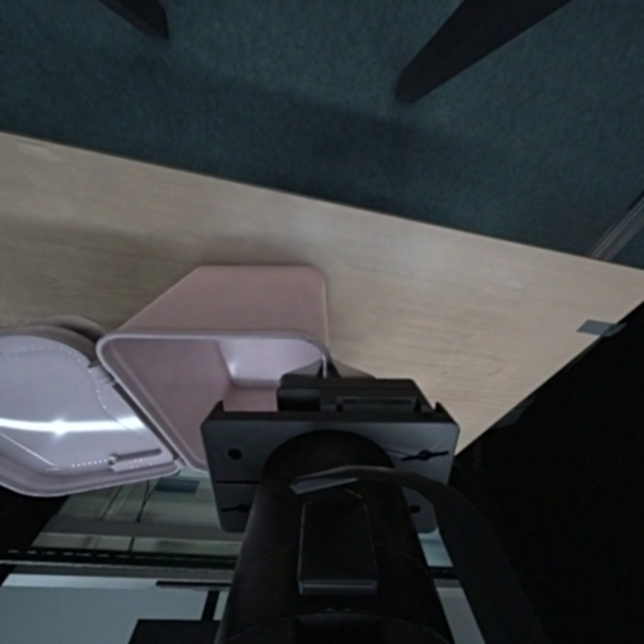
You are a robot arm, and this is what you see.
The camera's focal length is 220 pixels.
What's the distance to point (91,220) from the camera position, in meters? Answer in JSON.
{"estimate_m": 0.213}
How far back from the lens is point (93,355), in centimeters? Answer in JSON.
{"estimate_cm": 15.7}
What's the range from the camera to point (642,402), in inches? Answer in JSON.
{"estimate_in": 35.3}
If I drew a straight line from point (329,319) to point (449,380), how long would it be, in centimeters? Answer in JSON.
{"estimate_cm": 22.6}
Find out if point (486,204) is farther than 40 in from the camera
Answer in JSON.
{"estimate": false}
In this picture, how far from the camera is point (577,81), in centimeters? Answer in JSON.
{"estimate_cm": 56.8}
